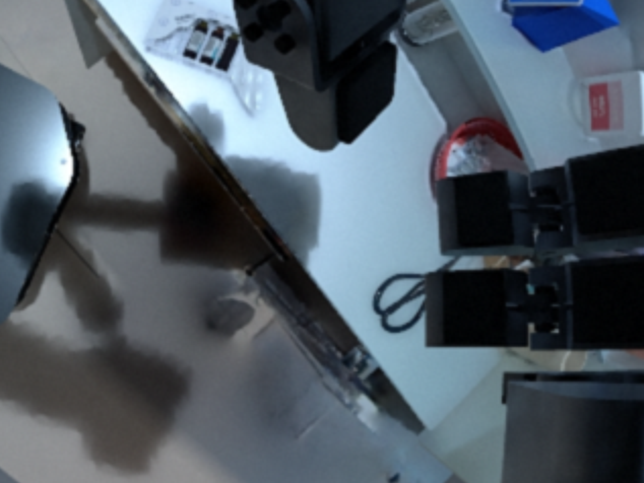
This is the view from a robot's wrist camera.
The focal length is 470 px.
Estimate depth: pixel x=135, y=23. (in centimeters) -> About 53.6 cm.
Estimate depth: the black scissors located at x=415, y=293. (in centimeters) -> About 74.3 cm.
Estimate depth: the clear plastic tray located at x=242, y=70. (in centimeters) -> About 58.0 cm.
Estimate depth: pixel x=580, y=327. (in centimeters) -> About 11.0 cm.
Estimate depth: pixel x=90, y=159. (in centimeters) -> About 125.0 cm.
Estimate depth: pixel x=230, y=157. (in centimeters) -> About 61.0 cm.
